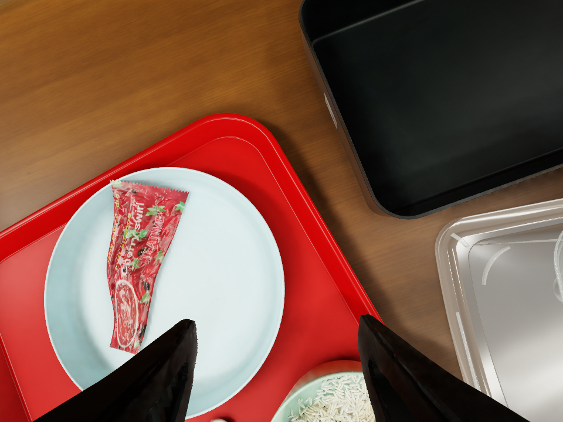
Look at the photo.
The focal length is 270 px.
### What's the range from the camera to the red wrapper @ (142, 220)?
21.8 centimetres

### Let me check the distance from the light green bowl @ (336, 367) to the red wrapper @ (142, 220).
18.0 centimetres

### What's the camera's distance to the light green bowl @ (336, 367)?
17.6 centimetres

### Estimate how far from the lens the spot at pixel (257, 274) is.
21.7 centimetres

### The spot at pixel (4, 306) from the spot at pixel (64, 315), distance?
6.9 centimetres

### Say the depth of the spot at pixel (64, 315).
21.5 centimetres

